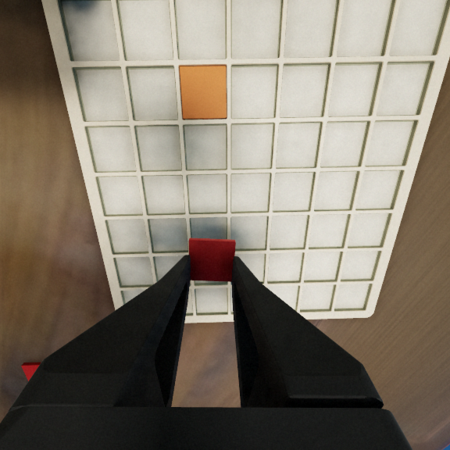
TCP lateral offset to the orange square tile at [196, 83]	8 millimeters left
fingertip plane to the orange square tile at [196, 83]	50 millimeters
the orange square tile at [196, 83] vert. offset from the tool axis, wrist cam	89 millimeters up
